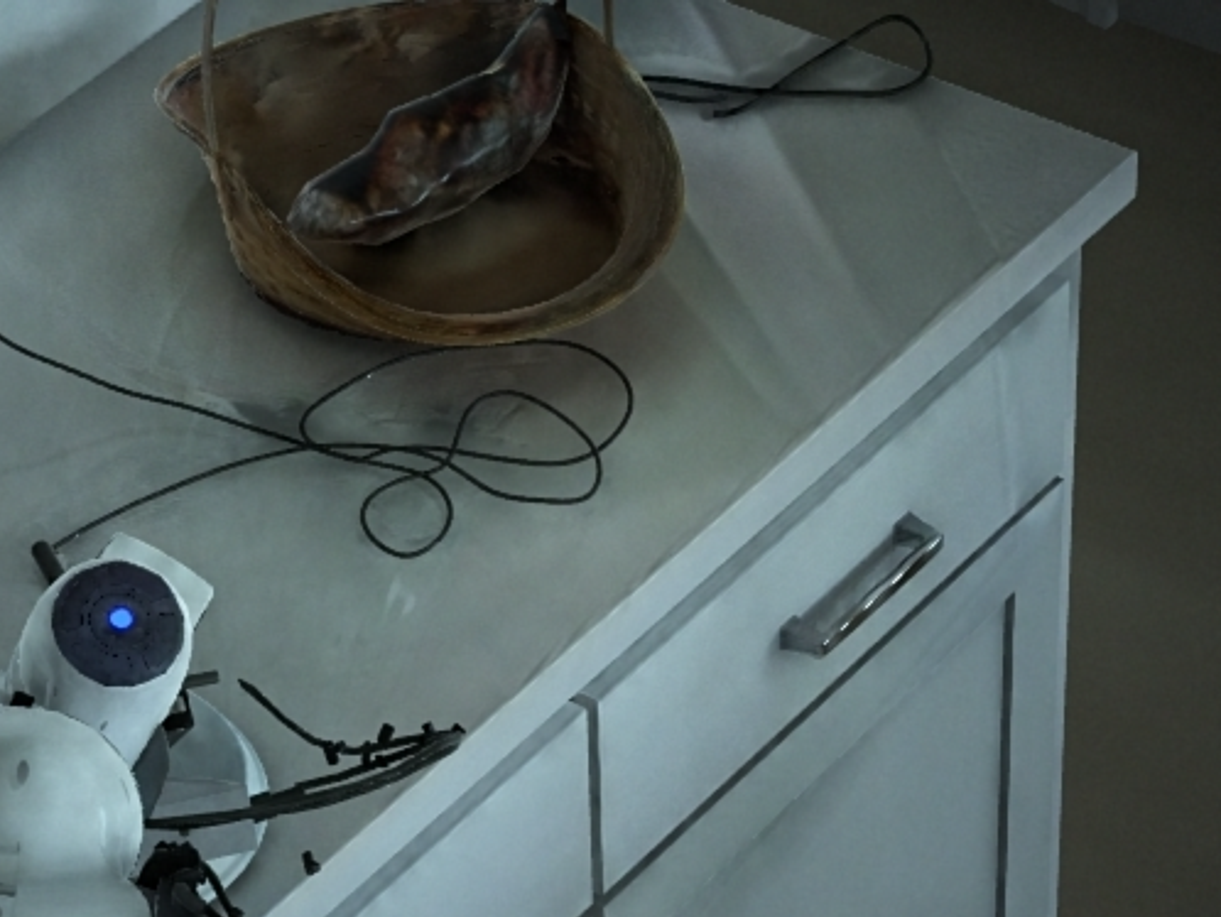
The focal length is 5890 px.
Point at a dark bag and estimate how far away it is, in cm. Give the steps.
Position in the image: (344, 204)
Opposite edges: (416, 100), (482, 193)
Size in the image = √((482 - 416)² + (193 - 100)²) = 114 px
Actual size ≈ 7.4 cm
Distance from the camera = focal length × actual size / size in the image = 5890 × 7.4 / 114 = 382.3 cm
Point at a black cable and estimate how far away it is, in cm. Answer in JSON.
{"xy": [47, 562], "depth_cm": 354.7}
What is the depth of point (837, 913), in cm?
395.3
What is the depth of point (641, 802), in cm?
365.0
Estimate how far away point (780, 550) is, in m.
3.68
